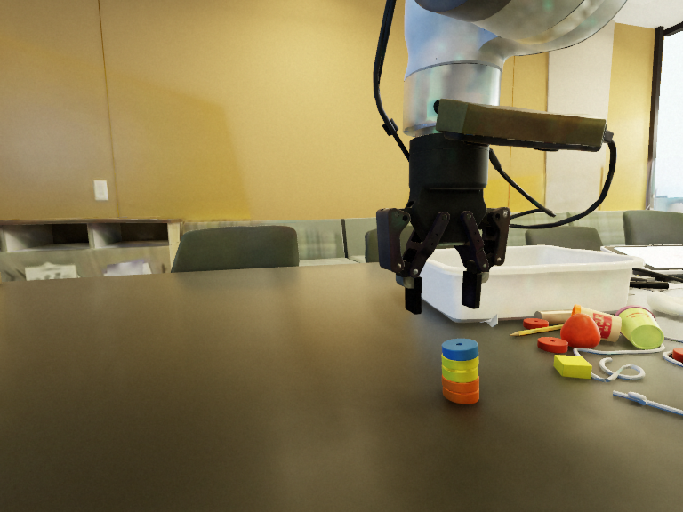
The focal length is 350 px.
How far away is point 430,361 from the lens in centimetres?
44.5

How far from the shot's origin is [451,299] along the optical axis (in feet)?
1.921

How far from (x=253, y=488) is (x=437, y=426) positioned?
15.9cm

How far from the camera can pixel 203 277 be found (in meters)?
1.087

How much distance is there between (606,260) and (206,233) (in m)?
1.123

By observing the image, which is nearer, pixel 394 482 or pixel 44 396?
pixel 394 482

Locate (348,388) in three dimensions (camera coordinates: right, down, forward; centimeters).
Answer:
(0.7, 14.2, 38.0)

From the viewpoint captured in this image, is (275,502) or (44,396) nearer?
(275,502)

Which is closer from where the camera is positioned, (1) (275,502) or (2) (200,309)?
(1) (275,502)

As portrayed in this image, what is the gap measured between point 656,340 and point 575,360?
0.157 meters

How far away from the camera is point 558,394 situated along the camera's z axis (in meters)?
0.360

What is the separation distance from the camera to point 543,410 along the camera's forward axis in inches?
13.05

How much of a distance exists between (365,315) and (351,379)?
257mm

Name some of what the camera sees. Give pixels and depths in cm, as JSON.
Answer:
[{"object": "white cord", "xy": [637, 368], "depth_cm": 39.5}, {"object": "orange disc", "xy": [457, 388], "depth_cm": 34.2}, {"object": "small yellow block", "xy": [574, 367], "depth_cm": 39.2}, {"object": "modelling clay tub", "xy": [646, 329], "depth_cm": 46.4}, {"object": "red rounded toy", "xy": [586, 334], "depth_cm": 46.0}]

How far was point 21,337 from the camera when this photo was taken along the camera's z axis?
0.563m

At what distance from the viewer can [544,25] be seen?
0.244 metres

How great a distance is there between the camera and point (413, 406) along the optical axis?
0.342 metres

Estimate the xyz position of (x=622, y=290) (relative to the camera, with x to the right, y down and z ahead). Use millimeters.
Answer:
(480, 59, 606)
